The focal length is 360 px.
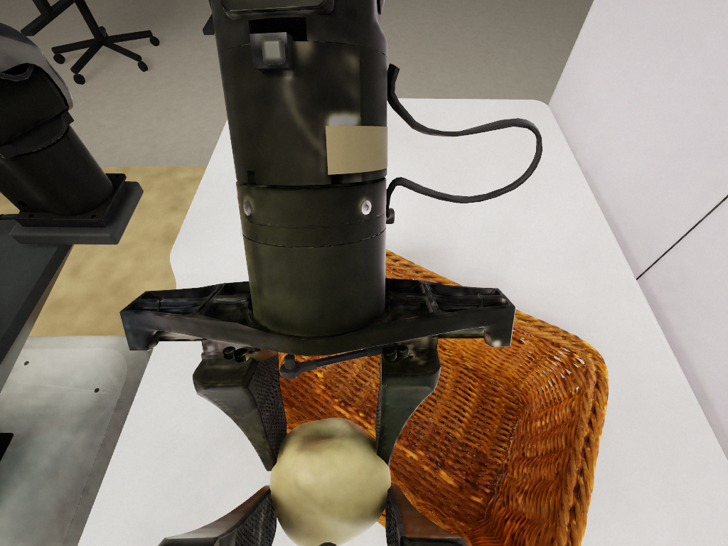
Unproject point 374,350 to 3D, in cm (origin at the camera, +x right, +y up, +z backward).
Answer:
(0.4, -3.1, -14.3)

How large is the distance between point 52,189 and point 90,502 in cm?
39.3

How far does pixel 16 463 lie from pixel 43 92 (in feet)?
1.589

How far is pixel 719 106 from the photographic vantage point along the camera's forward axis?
35.0cm

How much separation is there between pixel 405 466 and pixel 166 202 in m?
1.637

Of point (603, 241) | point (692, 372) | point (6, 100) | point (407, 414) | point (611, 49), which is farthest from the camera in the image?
point (611, 49)

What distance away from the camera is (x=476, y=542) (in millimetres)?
261

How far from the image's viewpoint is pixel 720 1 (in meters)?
0.351

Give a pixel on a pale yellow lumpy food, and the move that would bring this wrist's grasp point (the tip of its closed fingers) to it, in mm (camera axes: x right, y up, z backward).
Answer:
[317, 463], offset (-3, 36, 26)

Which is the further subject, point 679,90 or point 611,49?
point 611,49

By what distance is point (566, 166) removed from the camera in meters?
0.566

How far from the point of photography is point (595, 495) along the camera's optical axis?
1.019 ft

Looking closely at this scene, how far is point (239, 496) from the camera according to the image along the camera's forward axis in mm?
311

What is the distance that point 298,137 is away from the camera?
0.347 ft

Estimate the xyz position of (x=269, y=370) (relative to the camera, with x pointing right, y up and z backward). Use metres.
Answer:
(-0.046, -0.047, -0.174)

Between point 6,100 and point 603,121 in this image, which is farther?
point 603,121

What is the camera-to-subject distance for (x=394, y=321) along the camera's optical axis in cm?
13.6

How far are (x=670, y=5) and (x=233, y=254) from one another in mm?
598
